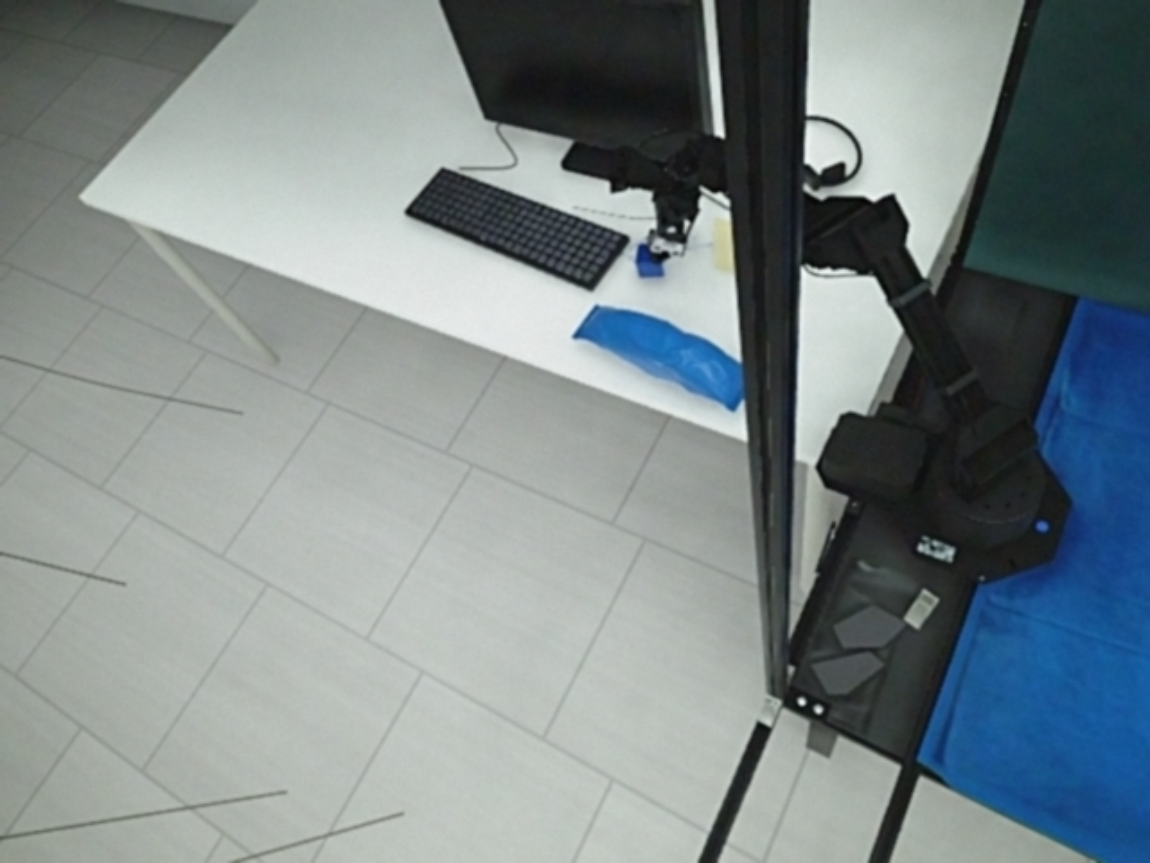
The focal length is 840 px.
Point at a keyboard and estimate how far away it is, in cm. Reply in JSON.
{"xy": [588, 256], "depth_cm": 143.4}
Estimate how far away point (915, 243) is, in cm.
133.4
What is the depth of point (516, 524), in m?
2.053
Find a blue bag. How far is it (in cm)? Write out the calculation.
Position in the image: (644, 337)
Opposite edges: (653, 377), (677, 325)
Size in pixels = √((677 − 653)² + (377 − 325)²) = 57 px
True size ≈ 9.2 cm
Distance = focal length × true size / size in pixels = 840 × 9.2 / 57 = 135.6 cm
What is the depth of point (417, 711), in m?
1.885
